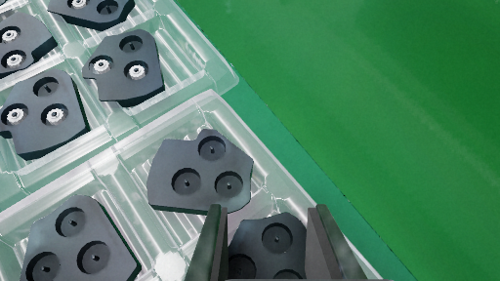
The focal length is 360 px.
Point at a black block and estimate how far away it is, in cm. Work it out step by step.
Location: (199, 186)
Endpoints: (150, 167), (251, 175)
Apparent size = sqrt((251 - 150)^2 + (175 - 167)^2) = 101 px
Actual size: about 4.7 cm
Depth = focal length * actual size / apparent size = 360 * 4.7 / 101 = 16.8 cm
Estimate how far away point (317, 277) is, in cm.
11.6
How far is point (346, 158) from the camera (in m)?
0.181
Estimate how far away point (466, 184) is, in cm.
17.4
